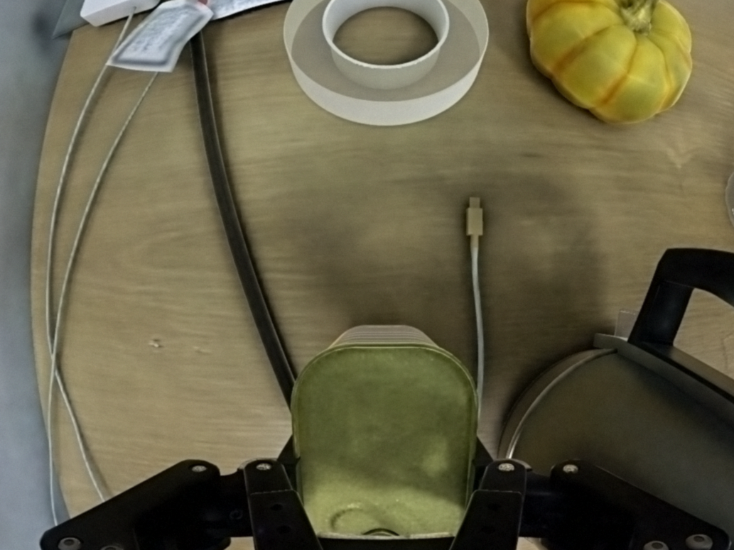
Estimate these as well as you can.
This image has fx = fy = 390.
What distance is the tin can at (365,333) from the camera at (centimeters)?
15.2 cm
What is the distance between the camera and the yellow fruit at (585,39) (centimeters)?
17.1 cm
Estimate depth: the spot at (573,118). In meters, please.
0.228 m
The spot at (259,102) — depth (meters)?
0.237 m
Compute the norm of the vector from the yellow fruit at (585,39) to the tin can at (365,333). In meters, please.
0.206 m
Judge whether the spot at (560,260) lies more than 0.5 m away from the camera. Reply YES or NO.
NO
